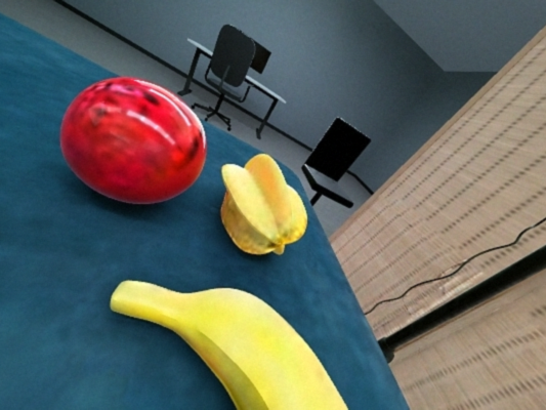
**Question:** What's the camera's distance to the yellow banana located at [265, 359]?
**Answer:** 0.078 meters

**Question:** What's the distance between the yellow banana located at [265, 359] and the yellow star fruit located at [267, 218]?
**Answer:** 0.080 meters

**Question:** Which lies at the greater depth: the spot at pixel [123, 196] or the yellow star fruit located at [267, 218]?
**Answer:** the yellow star fruit located at [267, 218]

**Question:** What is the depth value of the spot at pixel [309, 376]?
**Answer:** 0.078 meters

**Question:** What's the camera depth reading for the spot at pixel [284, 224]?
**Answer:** 0.138 meters

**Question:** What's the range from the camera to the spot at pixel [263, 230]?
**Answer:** 0.135 meters

